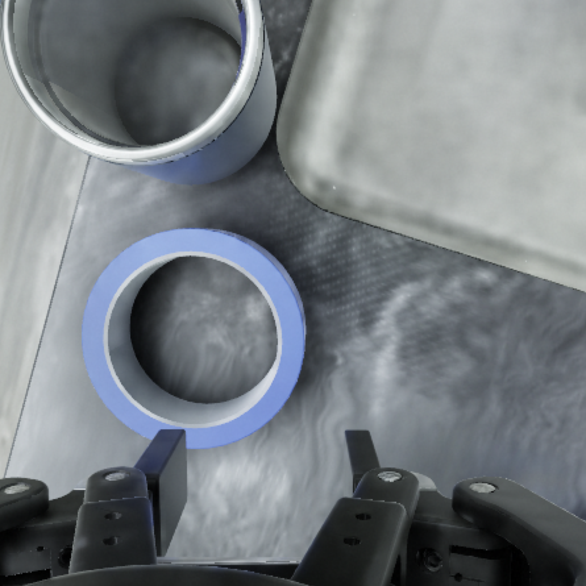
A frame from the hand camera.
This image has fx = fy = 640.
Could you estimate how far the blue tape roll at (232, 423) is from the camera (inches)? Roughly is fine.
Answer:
12 inches
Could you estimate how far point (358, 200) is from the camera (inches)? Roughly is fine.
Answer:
18 inches
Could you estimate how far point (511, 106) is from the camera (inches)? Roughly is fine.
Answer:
18 inches
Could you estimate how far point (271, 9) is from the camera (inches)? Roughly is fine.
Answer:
13 inches
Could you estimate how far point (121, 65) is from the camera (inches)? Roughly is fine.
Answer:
12 inches
